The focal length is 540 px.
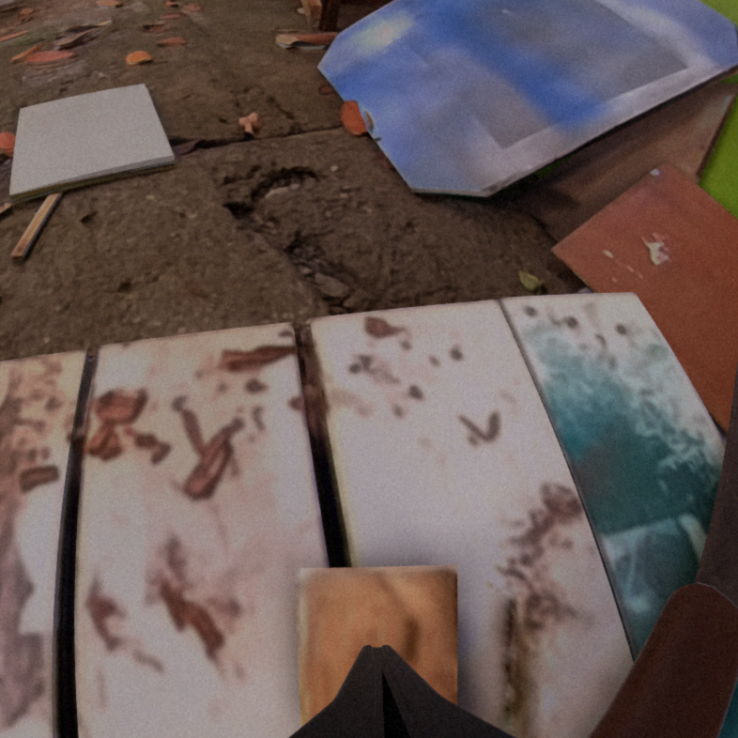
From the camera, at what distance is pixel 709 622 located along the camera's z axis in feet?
0.399

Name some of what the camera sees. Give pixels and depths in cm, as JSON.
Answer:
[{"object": "blue board", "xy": [505, 93], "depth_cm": 86.0}, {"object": "white board", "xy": [111, 137], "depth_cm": 82.2}, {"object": "machete", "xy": [713, 637], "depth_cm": 11.8}]

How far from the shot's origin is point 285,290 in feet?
2.230

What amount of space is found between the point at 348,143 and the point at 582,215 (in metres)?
0.434

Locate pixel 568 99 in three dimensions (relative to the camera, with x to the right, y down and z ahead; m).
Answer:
(0.335, -0.457, 0.798)

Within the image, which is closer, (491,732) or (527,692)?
(491,732)

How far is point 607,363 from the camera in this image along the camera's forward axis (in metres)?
0.213

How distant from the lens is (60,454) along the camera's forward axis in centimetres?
17.3

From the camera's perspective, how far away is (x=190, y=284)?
65.8cm

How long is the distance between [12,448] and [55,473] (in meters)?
0.025

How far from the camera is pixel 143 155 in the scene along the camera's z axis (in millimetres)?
798

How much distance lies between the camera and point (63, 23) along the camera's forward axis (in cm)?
132.6

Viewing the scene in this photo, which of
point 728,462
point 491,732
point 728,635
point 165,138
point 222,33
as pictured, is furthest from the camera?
point 222,33

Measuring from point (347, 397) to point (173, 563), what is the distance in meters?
0.084

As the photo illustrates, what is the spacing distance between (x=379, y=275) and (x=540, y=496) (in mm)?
599

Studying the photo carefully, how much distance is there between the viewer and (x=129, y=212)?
0.729 metres

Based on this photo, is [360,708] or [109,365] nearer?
[360,708]

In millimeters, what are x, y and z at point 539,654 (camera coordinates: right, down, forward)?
(51, 84, 139)
